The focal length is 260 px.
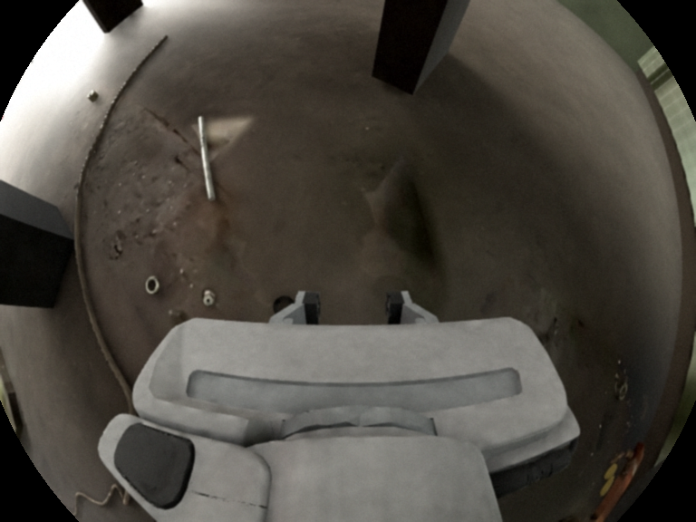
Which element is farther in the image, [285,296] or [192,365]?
[285,296]

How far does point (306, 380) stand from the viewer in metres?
0.094

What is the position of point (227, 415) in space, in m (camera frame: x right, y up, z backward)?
(-0.038, -0.049, -0.065)

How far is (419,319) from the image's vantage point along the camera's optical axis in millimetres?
141

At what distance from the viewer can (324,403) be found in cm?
8.6

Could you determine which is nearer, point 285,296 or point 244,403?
point 244,403

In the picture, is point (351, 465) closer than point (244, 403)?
Yes

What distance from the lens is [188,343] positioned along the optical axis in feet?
0.347

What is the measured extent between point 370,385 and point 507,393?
59 mm

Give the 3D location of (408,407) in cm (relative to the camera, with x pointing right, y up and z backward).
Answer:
(2.2, -5.5, -8.4)

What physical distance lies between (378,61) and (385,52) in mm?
23

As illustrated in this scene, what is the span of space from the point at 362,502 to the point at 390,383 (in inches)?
2.41

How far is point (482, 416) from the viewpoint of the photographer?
0.073 meters

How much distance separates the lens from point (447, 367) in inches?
3.85

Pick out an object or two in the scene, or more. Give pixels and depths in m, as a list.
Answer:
- long thin cable (77, 206): 0.253 m
- slender silver metal rod (206, 171): 0.275 m

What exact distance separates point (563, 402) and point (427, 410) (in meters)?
0.062

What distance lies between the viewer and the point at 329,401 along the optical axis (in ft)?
0.287

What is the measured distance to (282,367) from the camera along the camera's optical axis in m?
0.099
